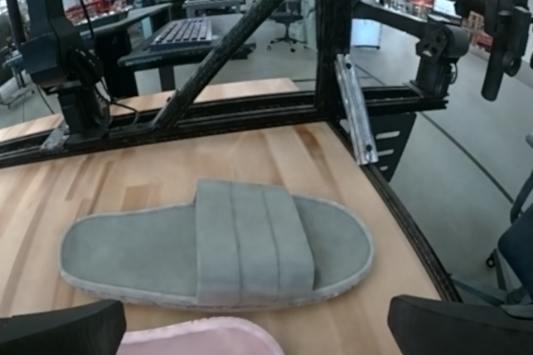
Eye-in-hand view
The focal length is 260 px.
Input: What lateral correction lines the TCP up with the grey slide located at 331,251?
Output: 6cm right
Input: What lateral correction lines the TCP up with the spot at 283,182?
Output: 4cm right
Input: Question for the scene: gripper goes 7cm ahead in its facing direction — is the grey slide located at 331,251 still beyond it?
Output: yep
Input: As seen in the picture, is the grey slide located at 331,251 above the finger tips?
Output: yep
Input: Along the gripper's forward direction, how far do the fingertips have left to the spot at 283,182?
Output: 21cm
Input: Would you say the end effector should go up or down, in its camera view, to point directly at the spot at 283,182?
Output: up
